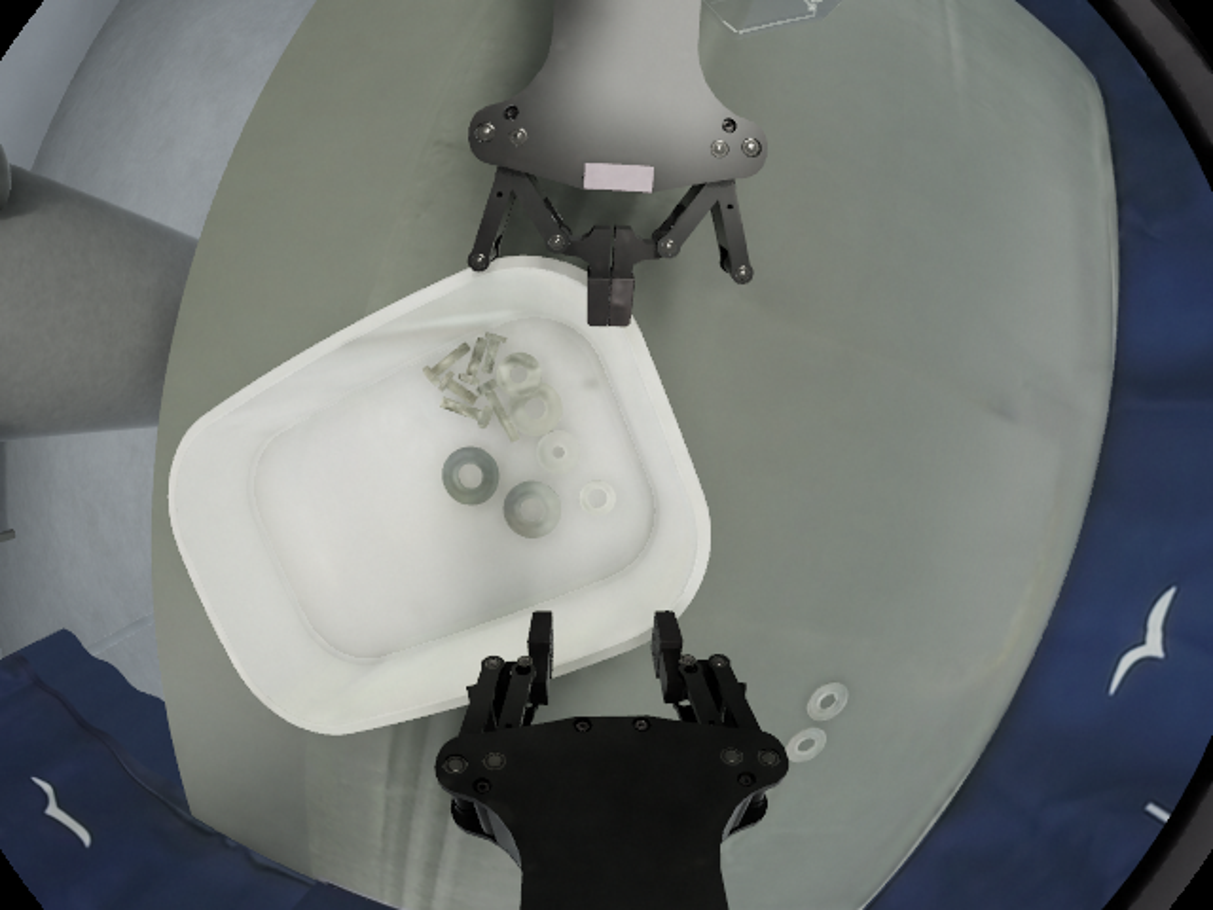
width across the large washer at pixel (455, 486): 1 in
